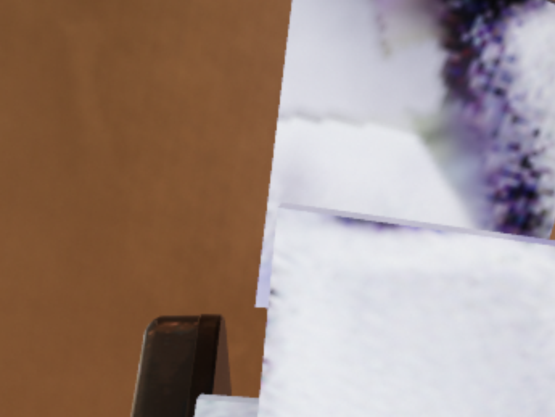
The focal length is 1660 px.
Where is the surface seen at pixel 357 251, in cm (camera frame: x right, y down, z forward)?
(0.5, 0.3, 10.4)

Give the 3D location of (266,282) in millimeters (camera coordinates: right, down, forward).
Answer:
(-1, 6, 141)

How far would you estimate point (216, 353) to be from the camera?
5.67 inches

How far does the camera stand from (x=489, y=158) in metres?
0.142

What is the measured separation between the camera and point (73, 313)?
0.238 meters

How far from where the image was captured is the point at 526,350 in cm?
10.7

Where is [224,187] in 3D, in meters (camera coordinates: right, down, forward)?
(-0.008, -0.003, 0.241)

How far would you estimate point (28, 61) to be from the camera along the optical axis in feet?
0.718

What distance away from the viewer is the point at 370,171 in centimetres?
13.9

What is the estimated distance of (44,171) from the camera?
0.227 m

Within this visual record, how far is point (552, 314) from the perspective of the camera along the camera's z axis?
0.106m

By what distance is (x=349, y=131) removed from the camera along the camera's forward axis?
136mm
